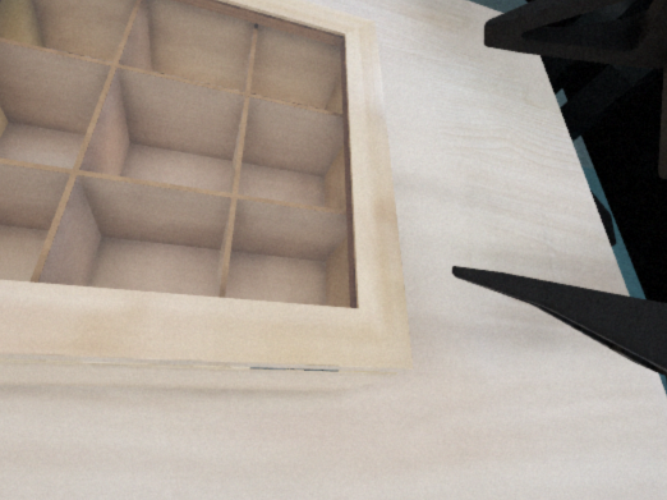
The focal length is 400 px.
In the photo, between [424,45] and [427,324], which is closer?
[427,324]

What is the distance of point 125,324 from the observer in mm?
145

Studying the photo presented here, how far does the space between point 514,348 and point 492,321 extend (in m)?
0.023

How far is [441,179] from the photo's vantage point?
347 mm

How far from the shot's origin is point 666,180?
1249mm

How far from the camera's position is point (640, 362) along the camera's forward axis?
0.477ft

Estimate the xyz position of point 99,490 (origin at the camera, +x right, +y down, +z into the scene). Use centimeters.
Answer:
(-10.8, 10.9, 19.7)

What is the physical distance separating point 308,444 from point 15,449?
0.138 m

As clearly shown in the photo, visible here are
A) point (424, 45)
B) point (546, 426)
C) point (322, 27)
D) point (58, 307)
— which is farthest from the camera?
point (424, 45)

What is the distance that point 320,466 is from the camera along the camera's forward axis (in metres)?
0.231

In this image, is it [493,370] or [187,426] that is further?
[493,370]

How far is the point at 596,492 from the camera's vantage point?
0.278m

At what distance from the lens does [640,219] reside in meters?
1.334

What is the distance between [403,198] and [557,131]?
0.795 feet

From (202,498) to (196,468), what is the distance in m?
0.013

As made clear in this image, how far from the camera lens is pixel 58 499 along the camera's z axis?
0.191 m

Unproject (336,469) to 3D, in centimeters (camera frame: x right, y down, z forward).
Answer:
(0.2, 11.8, 23.3)

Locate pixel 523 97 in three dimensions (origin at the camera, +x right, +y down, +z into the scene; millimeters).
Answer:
(218, -177, 442)

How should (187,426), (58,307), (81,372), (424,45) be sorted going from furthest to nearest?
1. (424,45)
2. (187,426)
3. (81,372)
4. (58,307)

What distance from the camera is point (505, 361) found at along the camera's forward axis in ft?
0.968

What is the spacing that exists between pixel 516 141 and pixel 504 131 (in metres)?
0.017

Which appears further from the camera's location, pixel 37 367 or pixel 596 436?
pixel 596 436

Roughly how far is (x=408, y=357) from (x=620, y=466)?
226mm
